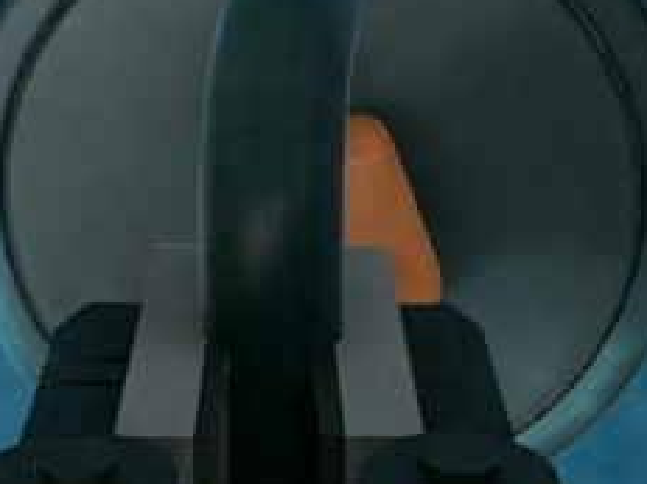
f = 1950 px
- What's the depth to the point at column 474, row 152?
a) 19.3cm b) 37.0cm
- a
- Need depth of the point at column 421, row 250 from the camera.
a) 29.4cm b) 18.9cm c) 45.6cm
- b
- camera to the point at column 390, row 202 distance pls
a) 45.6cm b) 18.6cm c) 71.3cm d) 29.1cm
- b
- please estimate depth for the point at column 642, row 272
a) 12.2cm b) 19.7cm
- b
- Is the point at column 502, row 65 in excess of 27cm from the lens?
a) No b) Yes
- a
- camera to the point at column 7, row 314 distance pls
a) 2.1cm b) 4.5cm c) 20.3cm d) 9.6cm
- c
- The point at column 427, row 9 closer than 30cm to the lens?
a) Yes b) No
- a
